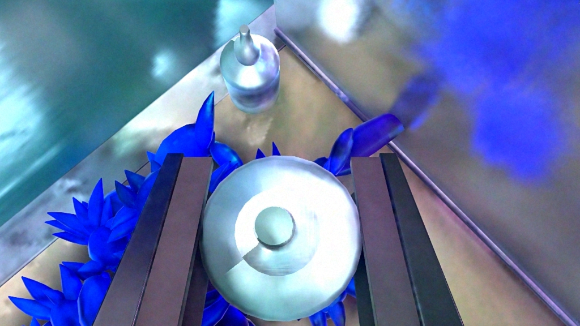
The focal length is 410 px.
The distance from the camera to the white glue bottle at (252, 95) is 10 in.
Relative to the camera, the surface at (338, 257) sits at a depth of 3 in.
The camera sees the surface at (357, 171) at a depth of 4 in.
